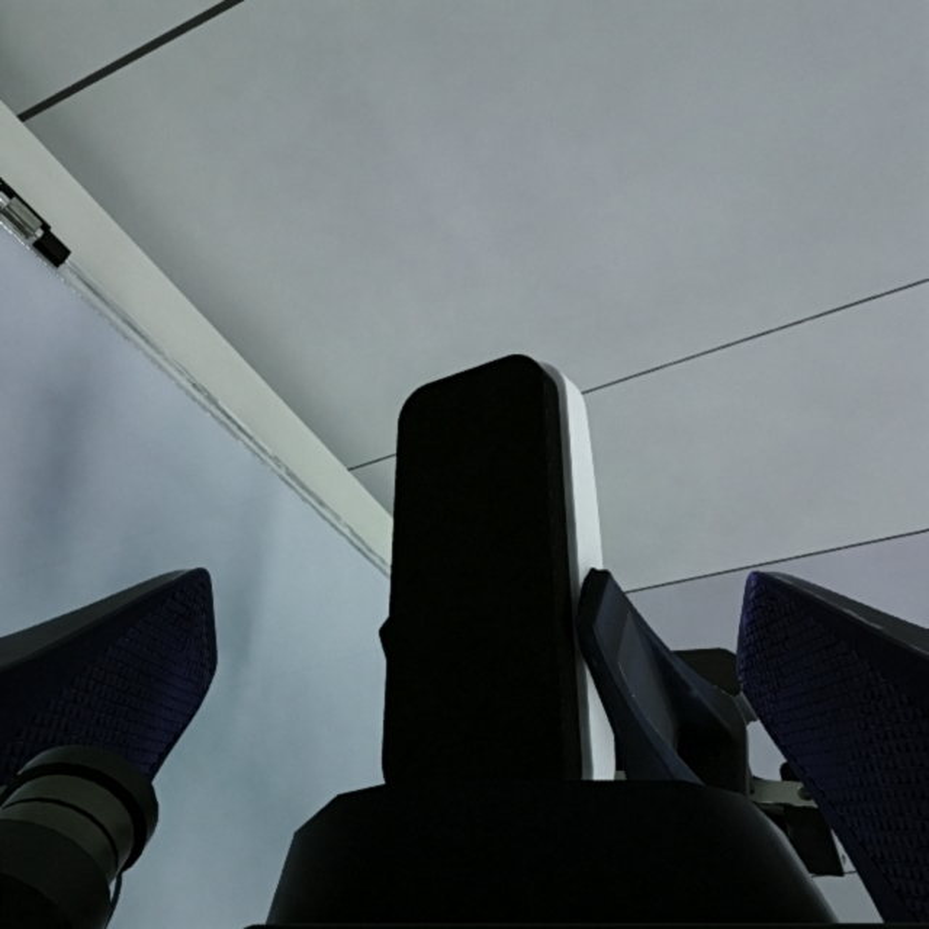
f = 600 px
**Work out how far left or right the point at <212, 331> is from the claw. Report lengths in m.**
For the point at <212, 331>: 0.201 m to the left.

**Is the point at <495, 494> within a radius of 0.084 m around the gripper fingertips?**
Yep.

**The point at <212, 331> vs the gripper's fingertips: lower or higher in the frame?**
The point at <212, 331> is higher in the frame.

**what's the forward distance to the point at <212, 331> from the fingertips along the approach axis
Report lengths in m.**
0.378 m from the fingertips.

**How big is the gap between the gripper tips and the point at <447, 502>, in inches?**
approx 2.5 in

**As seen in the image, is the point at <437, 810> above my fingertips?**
Nope.

